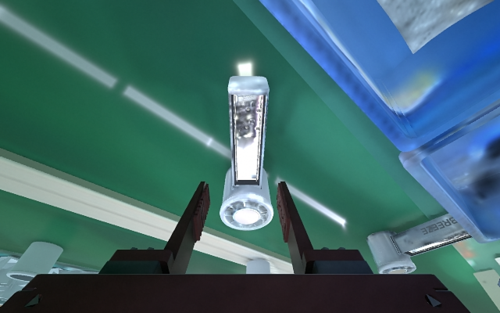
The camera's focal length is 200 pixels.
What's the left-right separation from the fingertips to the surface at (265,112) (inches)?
Right by 0.7 inches.

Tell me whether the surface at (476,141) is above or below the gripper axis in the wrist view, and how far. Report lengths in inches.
Up by 1.1 inches.

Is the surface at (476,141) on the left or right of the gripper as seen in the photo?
Right.

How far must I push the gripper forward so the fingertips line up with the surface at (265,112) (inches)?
0.4 inches.

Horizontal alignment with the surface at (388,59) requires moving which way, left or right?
Right.

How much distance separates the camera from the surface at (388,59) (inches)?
5.8 inches.

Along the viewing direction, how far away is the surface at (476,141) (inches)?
7.9 inches.

